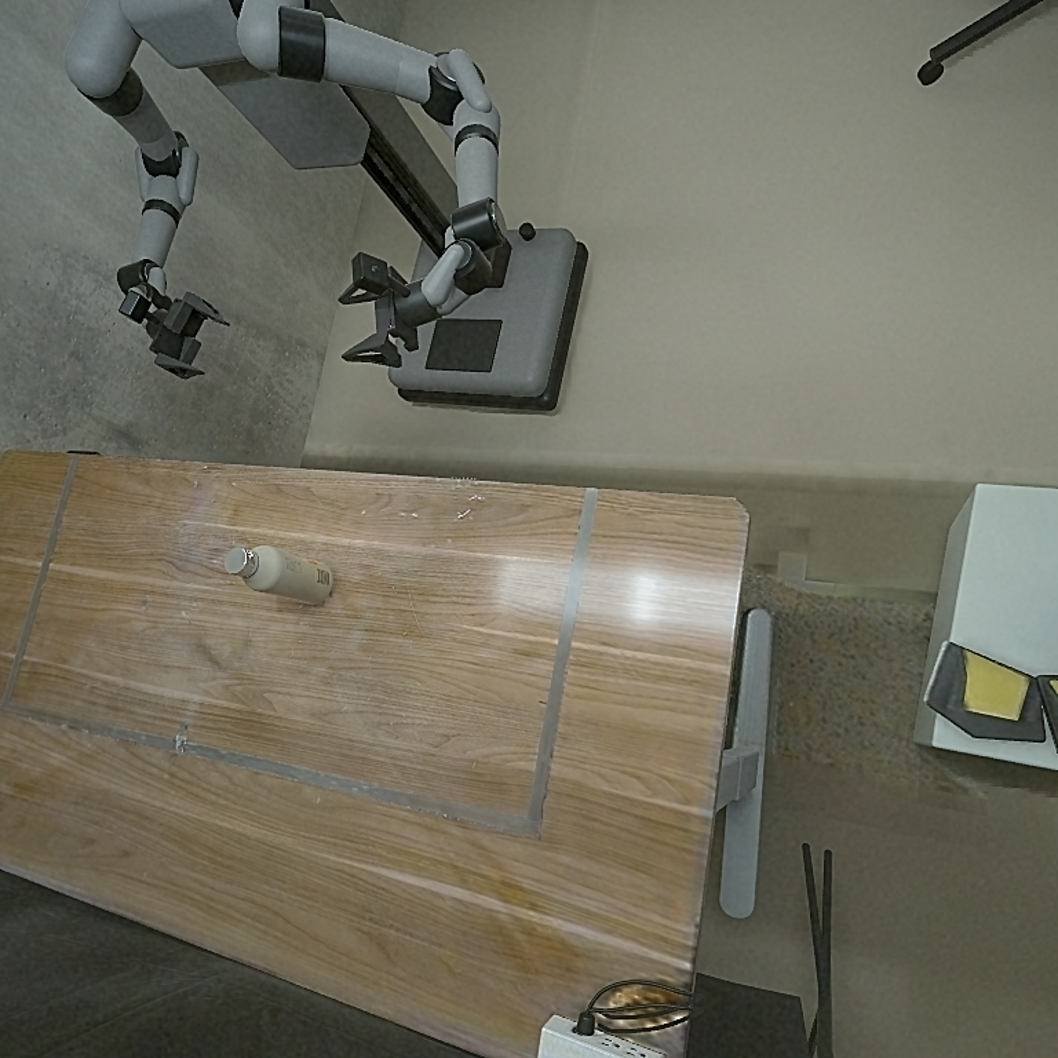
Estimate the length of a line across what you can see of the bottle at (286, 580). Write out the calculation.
Real size ≈ 6.2 cm
Endpoints: (281, 597), (295, 556)
Size in pixels = √((295 − 281)² + (597 − 556)²) = 43 px
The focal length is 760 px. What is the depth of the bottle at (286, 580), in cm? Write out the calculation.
Distance = focal length × real size / size in pixels = 760 × 6.2 / 43 = 109.6 cm
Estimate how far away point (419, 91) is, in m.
1.122
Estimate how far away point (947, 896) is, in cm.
152.6
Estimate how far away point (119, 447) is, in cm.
179.3
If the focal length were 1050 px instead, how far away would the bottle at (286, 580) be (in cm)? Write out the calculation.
Distance = focal length × real size / size in pixels = 1050 × 6.2 / 43 = 151.4 cm
